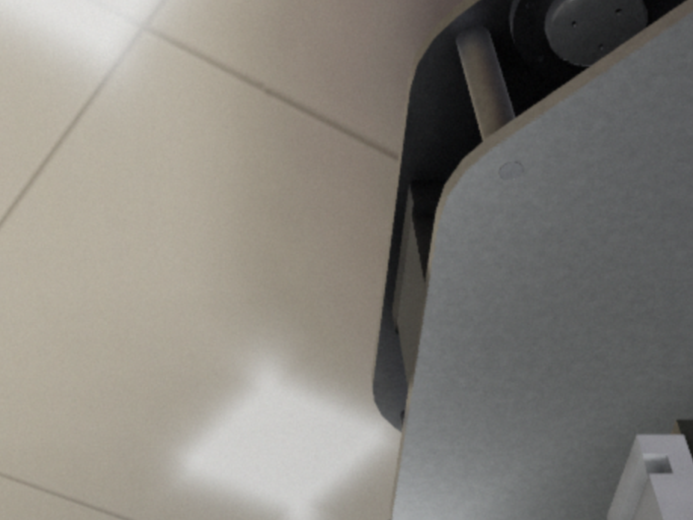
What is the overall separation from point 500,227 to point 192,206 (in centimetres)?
52.8

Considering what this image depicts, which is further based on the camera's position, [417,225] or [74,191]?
[74,191]

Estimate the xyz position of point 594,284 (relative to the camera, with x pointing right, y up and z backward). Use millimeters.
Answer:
(139, -14, -764)

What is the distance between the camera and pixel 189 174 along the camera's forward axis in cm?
117.5

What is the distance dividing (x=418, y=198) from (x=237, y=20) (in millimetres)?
303

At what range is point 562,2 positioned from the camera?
0.748 metres

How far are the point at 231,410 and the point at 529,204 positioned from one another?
757mm

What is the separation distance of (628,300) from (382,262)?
51.7cm

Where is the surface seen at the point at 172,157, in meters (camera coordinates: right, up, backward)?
(-0.155, 0.091, -1.159)

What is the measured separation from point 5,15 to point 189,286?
0.351 meters

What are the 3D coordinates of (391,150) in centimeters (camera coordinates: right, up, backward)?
(4.0, 9.8, -117.8)

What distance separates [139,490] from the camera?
1500 millimetres

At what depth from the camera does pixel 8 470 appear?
57.28 inches

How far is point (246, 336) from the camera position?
1333mm

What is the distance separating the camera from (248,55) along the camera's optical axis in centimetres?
108.9

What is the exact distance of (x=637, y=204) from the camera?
722mm

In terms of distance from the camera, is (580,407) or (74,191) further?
(74,191)

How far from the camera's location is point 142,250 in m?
1.235

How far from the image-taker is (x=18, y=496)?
4.888ft

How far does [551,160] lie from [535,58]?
0.385ft
